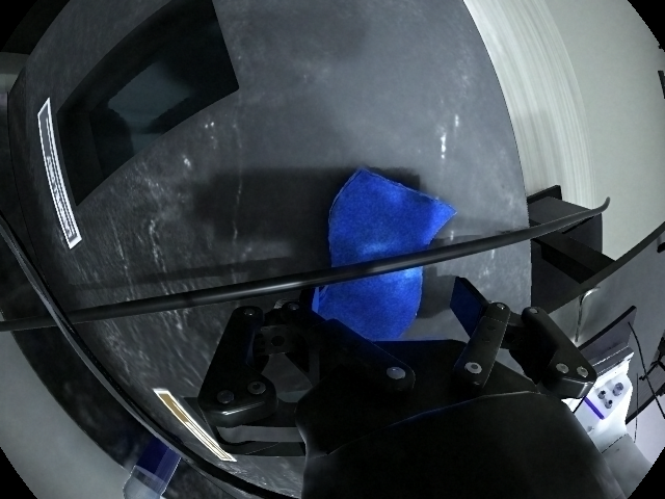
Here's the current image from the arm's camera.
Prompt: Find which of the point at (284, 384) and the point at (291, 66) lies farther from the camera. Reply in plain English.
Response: The point at (284, 384) is further.

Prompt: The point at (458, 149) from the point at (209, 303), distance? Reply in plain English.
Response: approx 182mm

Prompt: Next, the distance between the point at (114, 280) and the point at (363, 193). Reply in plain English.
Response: About 269mm, straight-line.

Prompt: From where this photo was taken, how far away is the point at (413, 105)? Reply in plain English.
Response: Depth: 154mm.

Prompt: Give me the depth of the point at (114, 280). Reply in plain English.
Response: I'd estimate 219mm.

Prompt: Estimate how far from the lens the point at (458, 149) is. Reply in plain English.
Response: The depth is 160mm.

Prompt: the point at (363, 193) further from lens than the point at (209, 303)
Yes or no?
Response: yes

